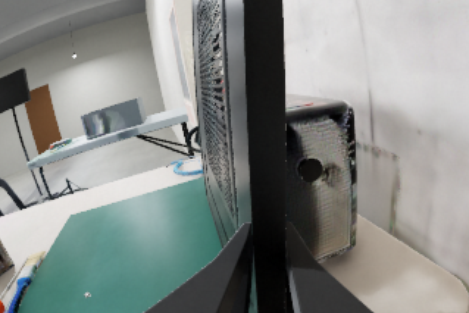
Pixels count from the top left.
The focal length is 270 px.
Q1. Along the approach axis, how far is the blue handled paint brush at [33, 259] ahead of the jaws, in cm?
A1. Looks like 7.0 cm.

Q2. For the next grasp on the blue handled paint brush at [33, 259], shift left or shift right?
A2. Hmm, left.

